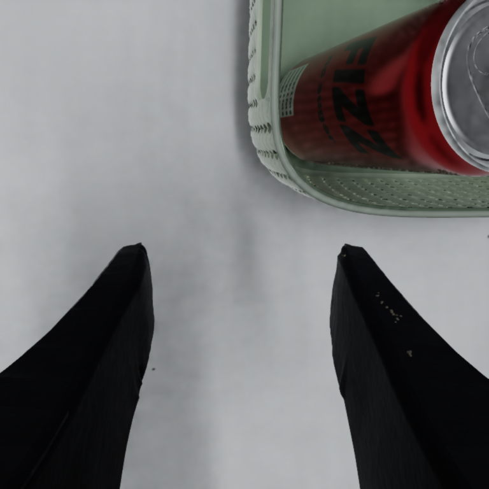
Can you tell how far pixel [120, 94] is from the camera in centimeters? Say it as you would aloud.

twenty-six centimetres

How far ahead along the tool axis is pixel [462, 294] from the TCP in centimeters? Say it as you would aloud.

sixteen centimetres

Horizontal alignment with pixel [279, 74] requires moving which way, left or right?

right

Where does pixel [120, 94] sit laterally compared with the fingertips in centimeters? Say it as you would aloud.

left six centimetres

